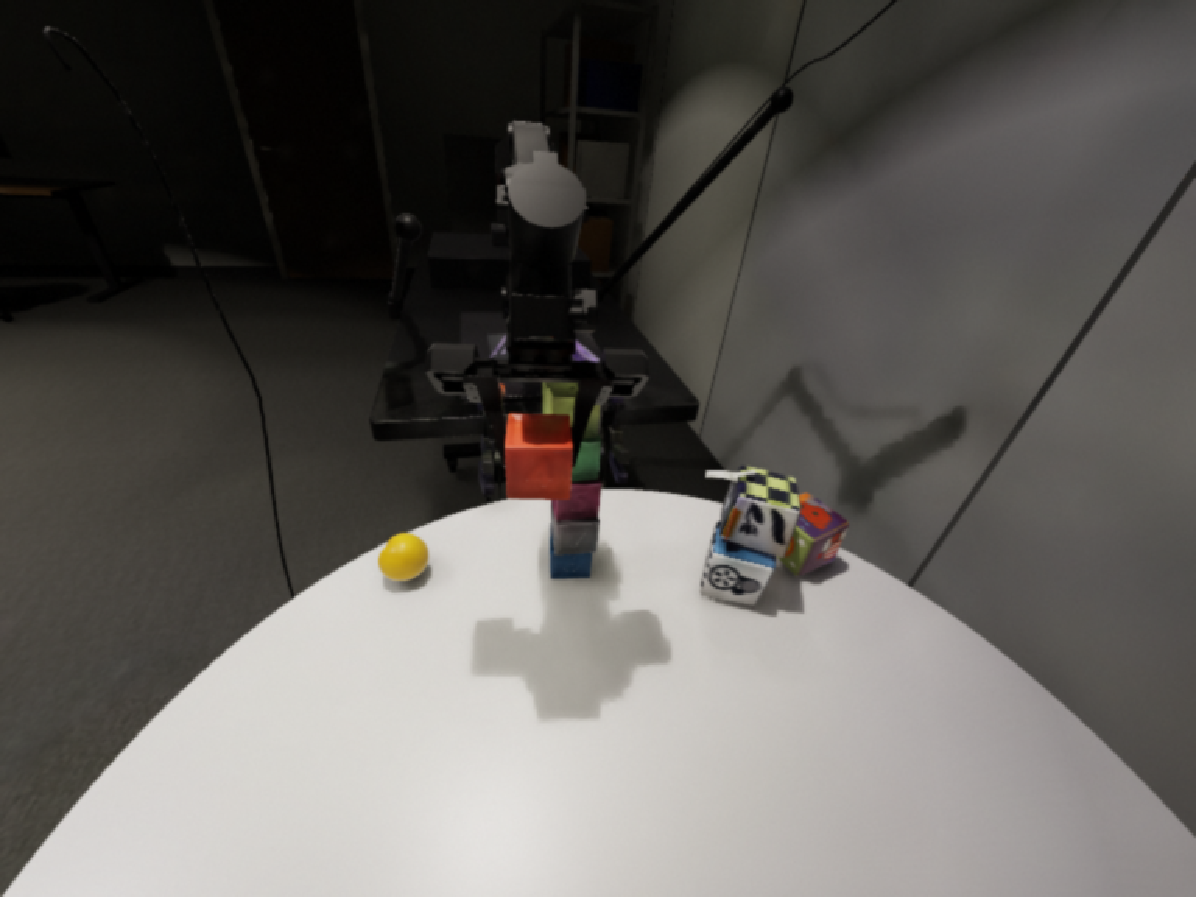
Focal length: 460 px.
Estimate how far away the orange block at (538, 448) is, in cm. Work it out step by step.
Physical size ≈ 7.4 cm
Opposite edges: (538, 414), (538, 499)
Apparent size = 499 - 414 = 85 px
Distance from the camera = focal length · physical size / apparent size = 460 · 7.4 / 85 = 40.0 cm
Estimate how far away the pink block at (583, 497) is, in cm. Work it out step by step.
Physical size ≈ 5.8 cm
Opposite edges: (553, 503), (601, 495)
Apparent size = √((601 - 553)² + (503 - 495)²) = 49 px
Distance from the camera = focal length · physical size / apparent size = 460 · 5.8 / 49 = 54.4 cm
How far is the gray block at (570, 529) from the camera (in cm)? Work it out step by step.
Physical size ≈ 6.2 cm
Opposite edges: (551, 529), (599, 529)
Apparent size = 599 - 551 = 48 px
Distance from the camera = focal length · physical size / apparent size = 460 · 6.2 / 48 = 59.4 cm
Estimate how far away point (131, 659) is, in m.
1.228
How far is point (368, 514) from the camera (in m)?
1.746
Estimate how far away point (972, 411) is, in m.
1.042
